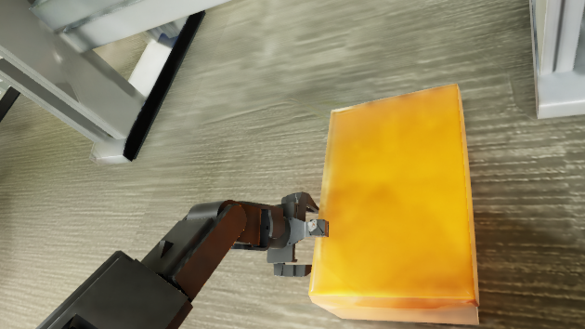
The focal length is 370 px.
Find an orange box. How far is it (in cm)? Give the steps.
Pixel: (448, 312)
Edges: (319, 306), (478, 314)
Size in the image = √((478 - 319)² + (314 - 306)²) = 159 px
Real size ≈ 25.2 cm
Depth = focal length × real size / size in the image = 370 × 25.2 / 159 = 58.6 cm
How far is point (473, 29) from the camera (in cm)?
93.0
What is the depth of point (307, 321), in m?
0.751
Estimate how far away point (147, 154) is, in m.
1.308
